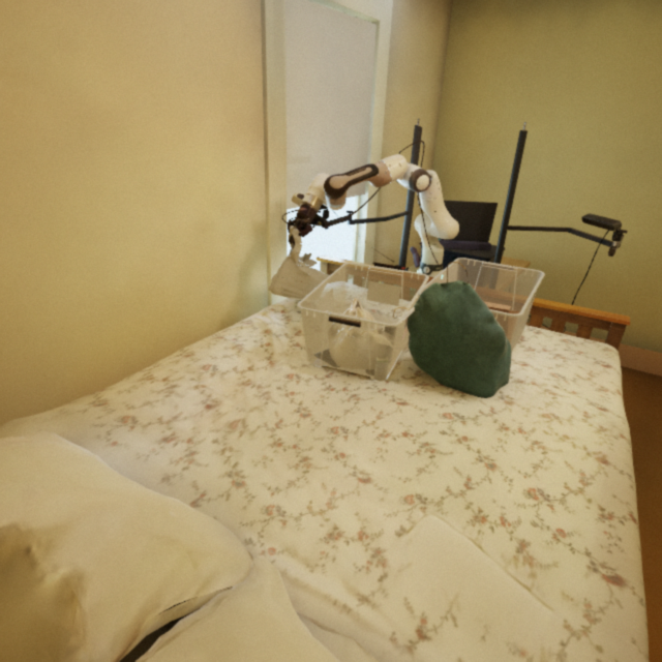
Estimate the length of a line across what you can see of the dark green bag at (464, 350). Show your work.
True span: about 40.7 cm
Edge pixels: (420, 296), (497, 390)
Apparent span = sqrt((497 - 420)^2 + (390 - 296)^2) = 122 px
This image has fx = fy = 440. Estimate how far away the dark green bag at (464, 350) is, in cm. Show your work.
Distance from the camera = focal length * true span / apparent span = 440 * 40.7 / 122 = 146.8 cm
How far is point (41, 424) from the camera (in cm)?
124.4
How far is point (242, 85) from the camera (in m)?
1.878
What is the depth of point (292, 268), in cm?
195.0
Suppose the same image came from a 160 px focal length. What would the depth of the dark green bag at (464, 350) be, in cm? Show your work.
Distance from the camera = focal length * true span / apparent span = 160 * 40.7 / 122 = 53.4 cm
